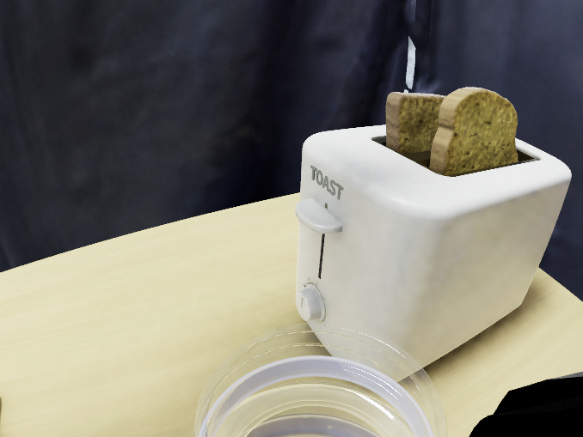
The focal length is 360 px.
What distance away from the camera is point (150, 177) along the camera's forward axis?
728 mm

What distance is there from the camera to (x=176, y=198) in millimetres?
776

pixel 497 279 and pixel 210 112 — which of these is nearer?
pixel 497 279

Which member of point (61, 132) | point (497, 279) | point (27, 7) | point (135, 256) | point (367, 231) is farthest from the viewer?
point (61, 132)

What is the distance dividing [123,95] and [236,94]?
0.22 meters

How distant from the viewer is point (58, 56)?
0.55 meters

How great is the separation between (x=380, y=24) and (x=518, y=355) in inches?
23.66

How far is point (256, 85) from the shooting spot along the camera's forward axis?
657 millimetres

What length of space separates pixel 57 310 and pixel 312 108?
536 mm

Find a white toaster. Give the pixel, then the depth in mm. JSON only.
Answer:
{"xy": [392, 229], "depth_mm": 192}

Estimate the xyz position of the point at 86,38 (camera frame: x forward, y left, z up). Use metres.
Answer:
(0.552, 0.382, 0.350)

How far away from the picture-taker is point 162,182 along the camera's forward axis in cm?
74.1

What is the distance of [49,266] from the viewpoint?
0.41 metres

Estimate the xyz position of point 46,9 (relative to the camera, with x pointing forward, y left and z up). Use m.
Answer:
(0.493, 0.453, 0.407)

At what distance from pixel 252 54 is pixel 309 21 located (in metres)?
0.12

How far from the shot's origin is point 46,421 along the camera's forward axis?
220 millimetres

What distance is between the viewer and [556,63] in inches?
17.27

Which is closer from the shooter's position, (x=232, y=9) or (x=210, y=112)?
(x=232, y=9)
